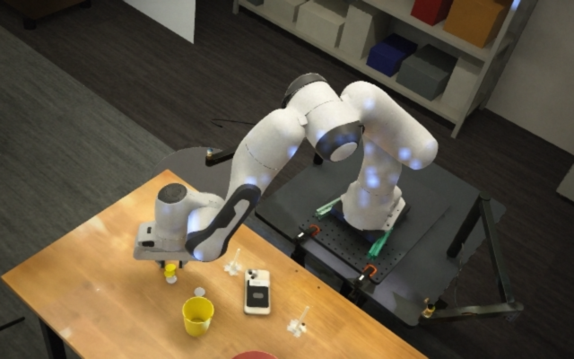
Operator: How far away does the smartphone at (257, 295) sit from the point where this was shot (m)? Roughly is fine.
Robot: approximately 1.6 m
Operator: Pixel (243, 323) and pixel (27, 206): which is further from the camera?
Robot: pixel (27, 206)
Operator: what is distance of the yellow cup at (195, 326) to the camera
[m] Roughly is fine.
Robot: approximately 1.4 m
